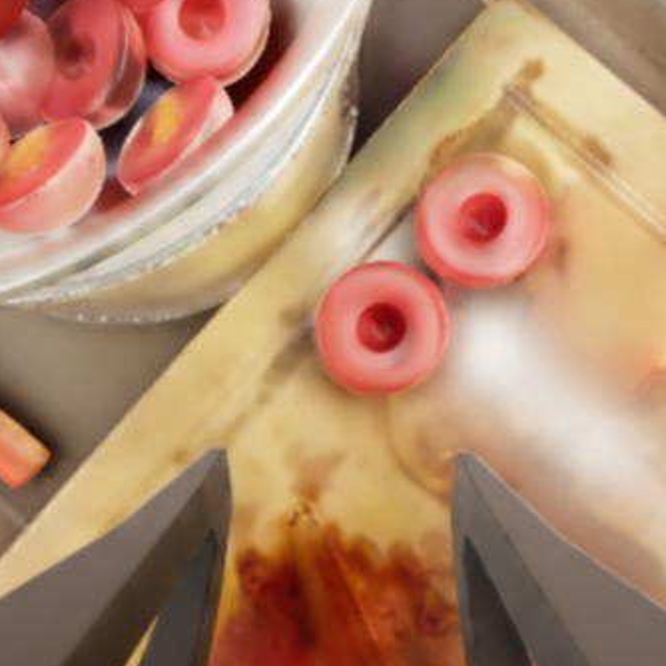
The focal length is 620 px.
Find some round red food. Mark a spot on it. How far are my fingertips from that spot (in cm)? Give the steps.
Where the fingertips would meet: pixel (341, 475), depth ≈ 11.7 cm
Round red food: pixel (373, 345), depth ≈ 16.8 cm
Forward = object depth − fingertip depth = 16.8 − 11.7 = 5.1 cm
Right of the fingertips ≈ 0.8 cm
Down from the fingertips ≈ -2.7 cm
Distance = √(forward² + right² + down²) = √(5.1² + 0.8² + (-2.7)²) = 5.8 cm
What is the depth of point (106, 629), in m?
0.06
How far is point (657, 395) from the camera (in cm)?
17.7
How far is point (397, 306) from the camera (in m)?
0.16
